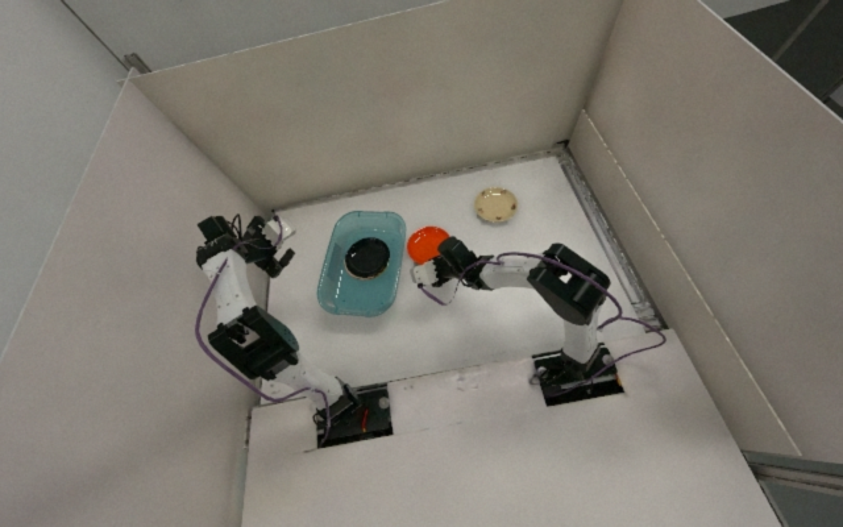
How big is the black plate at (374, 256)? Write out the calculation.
Real span: about 15.0 cm
Edge pixels: (345, 257), (389, 257)
Span in pixels = 389 - 345 = 44 px
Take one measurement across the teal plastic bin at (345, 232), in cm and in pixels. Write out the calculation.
Real span: about 25.0 cm
Edge pixels: (325, 256), (400, 269)
Span in pixels = sqrt((400 - 325)^2 + (269 - 256)^2) = 76 px
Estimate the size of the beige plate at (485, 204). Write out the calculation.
Real span: about 15.0 cm
Edge pixels: (474, 204), (517, 204)
Span in pixels = 517 - 474 = 43 px
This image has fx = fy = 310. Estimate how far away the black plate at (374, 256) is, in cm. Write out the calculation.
Distance = focal length * real span / span in pixels = 310 * 15.0 / 44 = 105.7 cm
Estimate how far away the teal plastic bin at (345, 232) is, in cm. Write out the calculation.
Distance = focal length * real span / span in pixels = 310 * 25.0 / 76 = 102.0 cm
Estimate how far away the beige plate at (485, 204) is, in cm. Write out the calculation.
Distance = focal length * real span / span in pixels = 310 * 15.0 / 43 = 108.1 cm
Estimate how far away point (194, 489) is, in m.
0.697
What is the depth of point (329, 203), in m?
1.205
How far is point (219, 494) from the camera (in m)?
0.761
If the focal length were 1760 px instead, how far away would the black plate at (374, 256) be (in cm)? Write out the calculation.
Distance = focal length * real span / span in pixels = 1760 * 15.0 / 44 = 600.0 cm
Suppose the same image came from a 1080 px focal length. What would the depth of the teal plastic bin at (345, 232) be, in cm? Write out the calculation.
Distance = focal length * real span / span in pixels = 1080 * 25.0 / 76 = 355.3 cm
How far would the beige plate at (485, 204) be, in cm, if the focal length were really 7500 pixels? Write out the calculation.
Distance = focal length * real span / span in pixels = 7500 * 15.0 / 43 = 2616.3 cm
